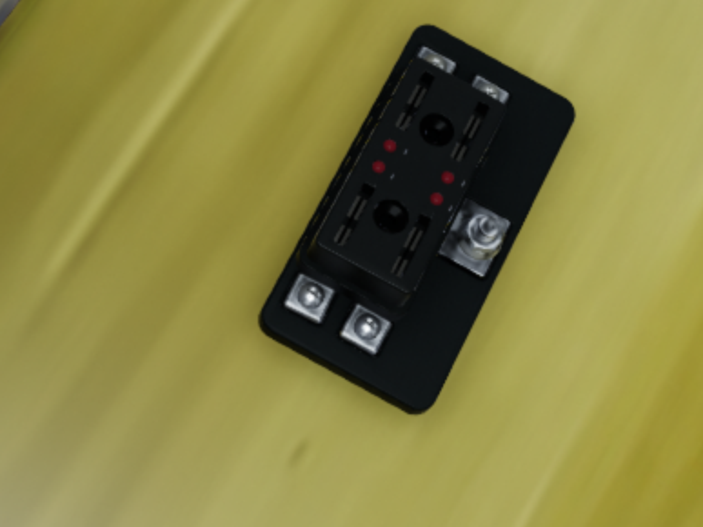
[request] distance from camera to the spot at (137, 249), in centimeters?
[reply] 54.8 centimeters
[request] What distance separates the spot at (487, 260) from the spot at (596, 457), in centimeters?
[reply] 5.9 centimeters
[request] Find the real distance, not the image one, between the spot at (28, 100) and the spot at (344, 166). Use centimeters.
[reply] 8.5 centimeters
[request] How far does the spot at (347, 438) sit from the spot at (137, 249), in centimeters?
[reply] 7.3 centimeters
[request] What's the z-distance of the spot at (347, 438) from the camera, in centimeters?
[reply] 54.4 centimeters
